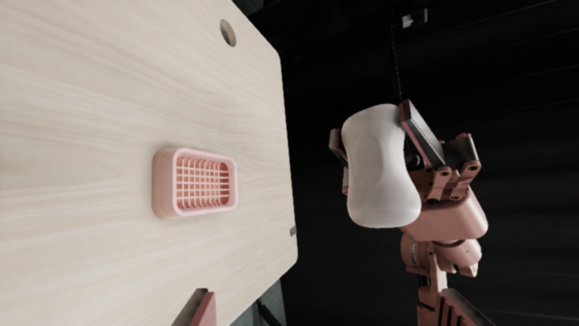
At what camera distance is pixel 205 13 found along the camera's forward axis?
391 millimetres

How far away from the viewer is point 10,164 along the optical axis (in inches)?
6.57

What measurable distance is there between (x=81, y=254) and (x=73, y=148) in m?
0.094

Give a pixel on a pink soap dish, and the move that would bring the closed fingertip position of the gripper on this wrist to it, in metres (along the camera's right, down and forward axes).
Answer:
(196,178), offset (-0.146, -0.032, 0.227)

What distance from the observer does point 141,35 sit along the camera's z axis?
0.276 m

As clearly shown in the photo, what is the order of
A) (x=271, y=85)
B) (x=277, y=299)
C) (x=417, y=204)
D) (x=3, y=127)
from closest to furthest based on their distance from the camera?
1. (x=417, y=204)
2. (x=3, y=127)
3. (x=271, y=85)
4. (x=277, y=299)

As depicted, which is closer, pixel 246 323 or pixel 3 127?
pixel 3 127

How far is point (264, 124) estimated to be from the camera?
1.768 ft

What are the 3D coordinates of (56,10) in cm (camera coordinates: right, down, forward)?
(-20.8, -13.6, 20.3)

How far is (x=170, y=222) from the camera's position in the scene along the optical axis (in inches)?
11.05

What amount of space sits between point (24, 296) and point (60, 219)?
5.5 centimetres

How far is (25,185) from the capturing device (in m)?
0.173

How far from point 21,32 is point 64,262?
0.615 feet

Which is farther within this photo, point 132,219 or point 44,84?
point 132,219

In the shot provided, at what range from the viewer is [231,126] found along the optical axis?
41.9 centimetres

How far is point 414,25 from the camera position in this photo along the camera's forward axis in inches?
48.15

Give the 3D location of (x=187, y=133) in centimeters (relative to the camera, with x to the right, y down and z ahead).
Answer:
(-14.5, -4.2, 32.3)

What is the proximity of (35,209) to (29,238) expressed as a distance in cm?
2.1
